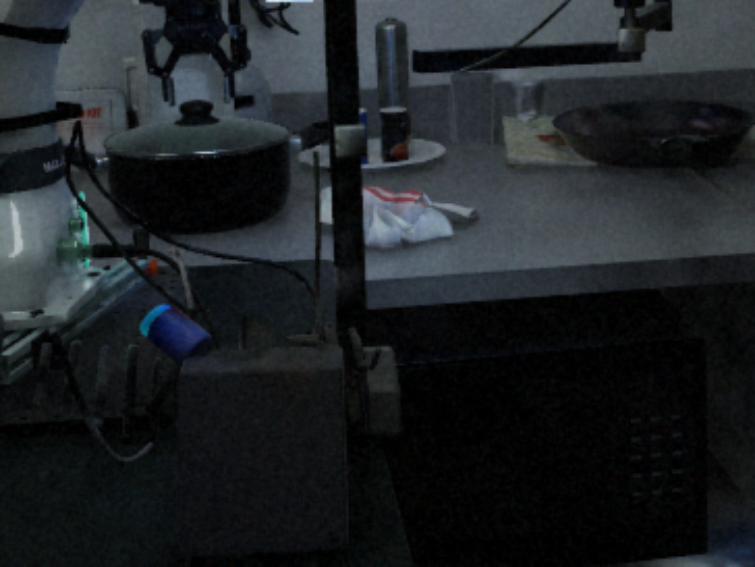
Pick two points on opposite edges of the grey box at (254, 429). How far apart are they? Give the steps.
True size ≈ 10.9 cm
Edges: (178, 434), (344, 425)
Apparent size = sqrt((344 - 178)^2 + (434 - 425)^2) = 166 px
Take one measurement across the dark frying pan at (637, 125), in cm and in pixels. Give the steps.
True size ≈ 27.4 cm
Edges: (562, 135), (746, 135)
Apparent size = 746 - 562 = 184 px
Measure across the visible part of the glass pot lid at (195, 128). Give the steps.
True size ≈ 20.2 cm
Edges: (136, 128), (288, 128)
Apparent size = 288 - 136 = 152 px
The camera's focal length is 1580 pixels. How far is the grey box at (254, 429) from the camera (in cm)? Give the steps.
Distance = focal length * true size / apparent size = 1580 * 10.9 / 166 = 103.7 cm
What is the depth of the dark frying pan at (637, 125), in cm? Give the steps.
Distance = focal length * true size / apparent size = 1580 * 27.4 / 184 = 235.3 cm
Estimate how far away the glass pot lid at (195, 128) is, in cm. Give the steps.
Distance = focal length * true size / apparent size = 1580 * 20.2 / 152 = 210.0 cm
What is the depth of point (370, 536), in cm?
105.1
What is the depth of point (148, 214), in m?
2.030
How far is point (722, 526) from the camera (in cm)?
207.8
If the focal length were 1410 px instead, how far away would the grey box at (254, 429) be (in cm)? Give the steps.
Distance = focal length * true size / apparent size = 1410 * 10.9 / 166 = 92.6 cm
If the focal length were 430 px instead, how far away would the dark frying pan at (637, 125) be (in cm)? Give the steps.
Distance = focal length * true size / apparent size = 430 * 27.4 / 184 = 64.0 cm
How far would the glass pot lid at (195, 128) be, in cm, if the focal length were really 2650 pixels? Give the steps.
Distance = focal length * true size / apparent size = 2650 * 20.2 / 152 = 352.2 cm
